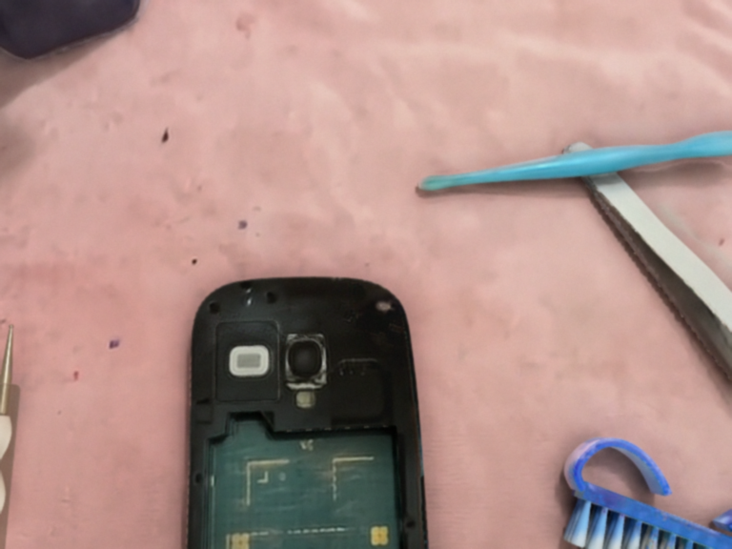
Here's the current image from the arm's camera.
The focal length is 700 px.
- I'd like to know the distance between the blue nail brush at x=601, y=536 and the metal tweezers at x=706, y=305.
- 2.7 inches.
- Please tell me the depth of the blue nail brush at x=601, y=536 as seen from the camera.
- 7.1 inches.
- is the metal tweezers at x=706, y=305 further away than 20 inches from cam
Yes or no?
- No.
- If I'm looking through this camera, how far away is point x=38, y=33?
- 8.5 inches.
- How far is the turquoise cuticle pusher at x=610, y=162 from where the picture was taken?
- 8.0 inches.
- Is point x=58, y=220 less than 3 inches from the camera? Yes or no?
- No.
